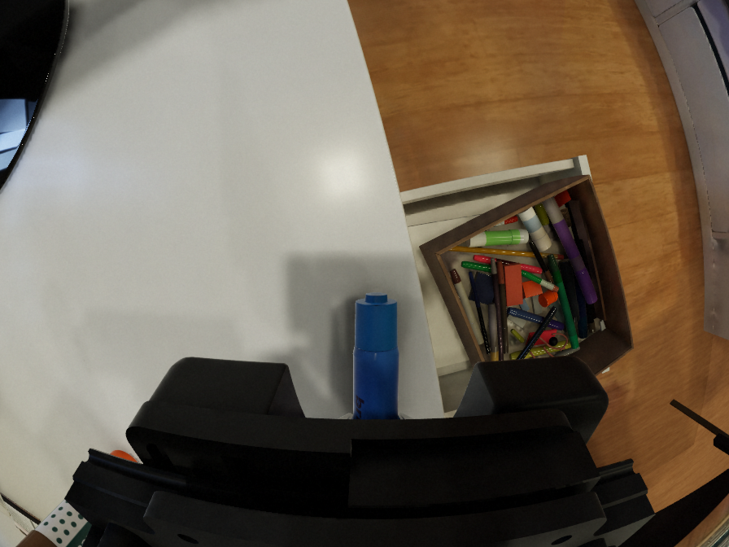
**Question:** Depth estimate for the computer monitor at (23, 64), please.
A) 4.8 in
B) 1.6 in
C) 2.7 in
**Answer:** A

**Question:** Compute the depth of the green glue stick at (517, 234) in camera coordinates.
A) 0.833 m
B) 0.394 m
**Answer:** B

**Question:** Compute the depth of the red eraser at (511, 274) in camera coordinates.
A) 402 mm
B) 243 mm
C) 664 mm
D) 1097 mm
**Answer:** A

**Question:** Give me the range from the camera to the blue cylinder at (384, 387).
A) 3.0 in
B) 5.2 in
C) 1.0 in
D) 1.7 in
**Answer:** B

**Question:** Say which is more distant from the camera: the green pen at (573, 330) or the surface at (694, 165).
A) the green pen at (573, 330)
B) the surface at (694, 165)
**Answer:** B

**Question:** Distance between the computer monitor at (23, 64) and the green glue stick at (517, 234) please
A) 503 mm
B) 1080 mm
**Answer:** A

